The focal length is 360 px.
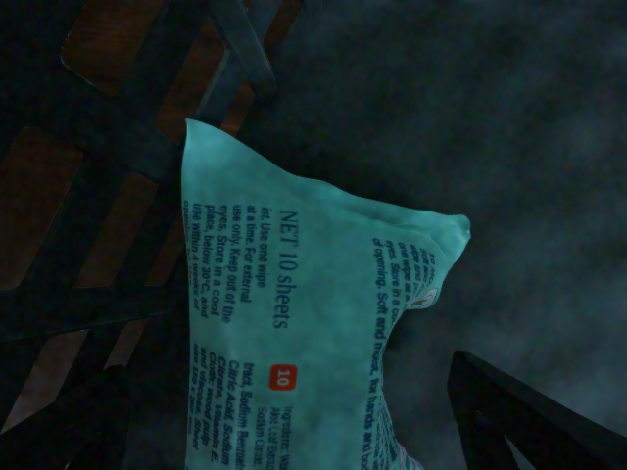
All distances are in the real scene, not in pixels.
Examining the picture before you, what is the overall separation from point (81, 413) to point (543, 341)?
12.8 cm

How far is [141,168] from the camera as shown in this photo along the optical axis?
0.074 metres

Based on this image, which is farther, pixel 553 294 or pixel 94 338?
pixel 553 294

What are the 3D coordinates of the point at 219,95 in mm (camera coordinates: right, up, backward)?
(-23, 34, -89)

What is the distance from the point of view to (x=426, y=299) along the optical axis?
8.9 centimetres

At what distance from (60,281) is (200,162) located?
0.113ft

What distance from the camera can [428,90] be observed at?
0.410 feet

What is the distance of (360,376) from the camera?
67mm

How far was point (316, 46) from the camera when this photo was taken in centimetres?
12.3

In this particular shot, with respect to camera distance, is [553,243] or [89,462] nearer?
[89,462]

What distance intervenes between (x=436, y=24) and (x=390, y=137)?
0.143ft

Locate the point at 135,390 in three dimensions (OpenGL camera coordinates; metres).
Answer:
(-0.055, -0.048, -0.112)

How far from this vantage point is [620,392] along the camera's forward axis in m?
0.114

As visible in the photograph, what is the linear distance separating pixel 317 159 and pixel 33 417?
0.100 metres

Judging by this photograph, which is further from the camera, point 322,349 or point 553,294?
point 553,294

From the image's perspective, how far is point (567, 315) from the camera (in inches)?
4.58

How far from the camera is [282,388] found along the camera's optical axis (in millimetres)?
66
